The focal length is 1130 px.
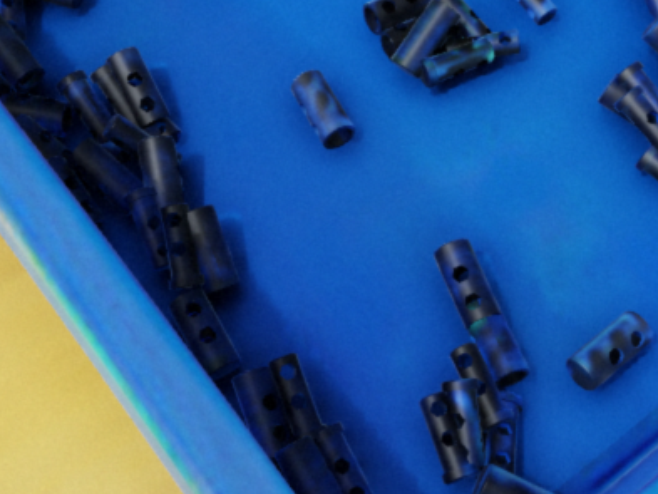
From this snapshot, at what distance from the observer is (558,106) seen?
0.907 feet

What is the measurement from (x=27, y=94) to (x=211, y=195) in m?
0.050

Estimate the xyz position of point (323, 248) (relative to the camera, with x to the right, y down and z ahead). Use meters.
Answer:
(-0.001, 0.000, 0.255)

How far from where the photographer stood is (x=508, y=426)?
23.1 centimetres

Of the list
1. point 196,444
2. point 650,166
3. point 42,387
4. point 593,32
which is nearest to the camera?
point 196,444

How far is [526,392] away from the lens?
0.240 meters

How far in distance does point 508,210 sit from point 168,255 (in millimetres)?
79

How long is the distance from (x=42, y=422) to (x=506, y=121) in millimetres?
128

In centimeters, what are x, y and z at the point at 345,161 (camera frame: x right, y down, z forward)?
(0.4, -2.0, 26.7)

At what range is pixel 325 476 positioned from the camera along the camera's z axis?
0.221 metres

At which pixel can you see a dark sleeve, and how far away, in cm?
(620,352), 23.8 cm

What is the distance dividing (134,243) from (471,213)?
0.253 ft

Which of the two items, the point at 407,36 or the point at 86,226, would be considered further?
the point at 407,36

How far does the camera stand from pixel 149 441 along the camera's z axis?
0.180 metres

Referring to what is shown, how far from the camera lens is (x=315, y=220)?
0.849ft

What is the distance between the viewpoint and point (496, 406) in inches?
9.06

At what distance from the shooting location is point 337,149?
0.268 meters

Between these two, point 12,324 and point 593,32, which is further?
point 593,32
